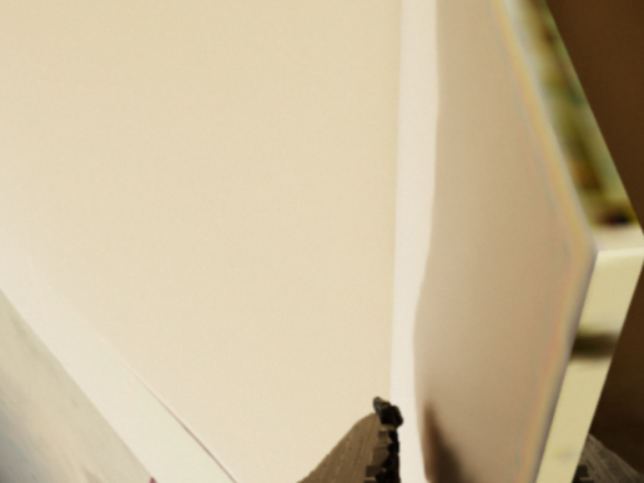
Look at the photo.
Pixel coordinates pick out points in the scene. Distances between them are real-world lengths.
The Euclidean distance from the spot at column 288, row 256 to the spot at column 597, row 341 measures 13.6 cm.
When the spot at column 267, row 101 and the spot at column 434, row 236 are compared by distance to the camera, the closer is the spot at column 434, row 236.
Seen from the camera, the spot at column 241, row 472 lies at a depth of 31.2 cm.
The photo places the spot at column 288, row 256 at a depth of 19.7 cm.
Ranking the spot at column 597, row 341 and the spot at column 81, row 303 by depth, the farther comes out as the spot at column 81, row 303.
